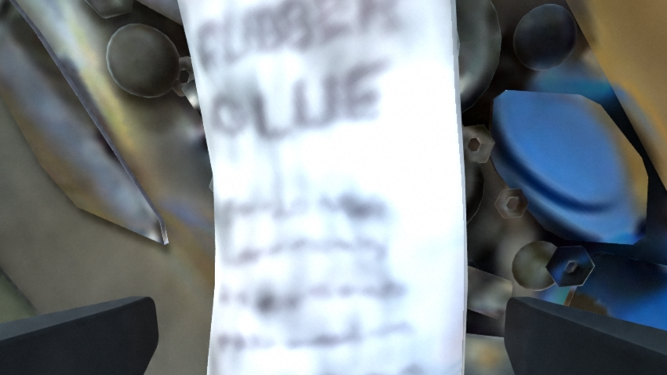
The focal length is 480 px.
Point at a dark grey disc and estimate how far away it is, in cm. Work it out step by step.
Pixel: (154, 66)
Edges: (123, 89), (161, 32)
Size in the image = √((161 - 123)² + (89 - 32)²) = 69 px
True size ≈ 1.6 cm
Distance from the camera = focal length × true size / size in the image = 480 × 1.6 / 69 = 11.1 cm
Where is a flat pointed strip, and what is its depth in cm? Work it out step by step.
Pixel: (77, 150)
Edges: (19, 127), (78, 89)
Size in the image = √((78 - 19)² + (127 - 89)²) = 70 px
True size ≈ 1.8 cm
Distance from the camera = focal length × true size / size in the image = 480 × 1.8 / 70 = 12.3 cm
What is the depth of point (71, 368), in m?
0.072
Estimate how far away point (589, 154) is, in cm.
11.8
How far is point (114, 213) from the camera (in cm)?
12.3
